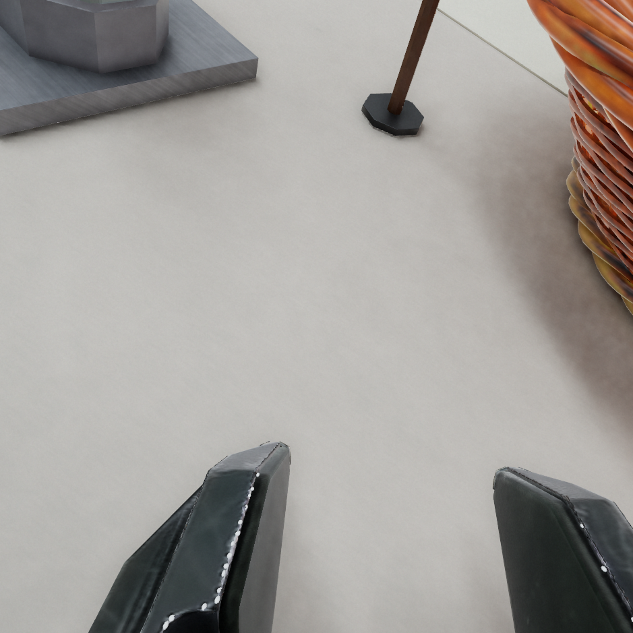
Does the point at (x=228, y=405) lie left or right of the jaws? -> Left
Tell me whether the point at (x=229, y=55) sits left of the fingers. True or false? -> True
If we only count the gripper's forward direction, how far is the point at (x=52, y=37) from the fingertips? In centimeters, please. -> 12.0 centimeters
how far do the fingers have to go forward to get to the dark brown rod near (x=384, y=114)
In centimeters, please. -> 16.9 centimeters
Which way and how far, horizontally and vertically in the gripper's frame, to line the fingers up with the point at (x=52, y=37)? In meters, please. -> Left: 0.107 meters, then up: 0.081 meters
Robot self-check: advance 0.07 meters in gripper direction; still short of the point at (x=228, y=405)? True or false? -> False
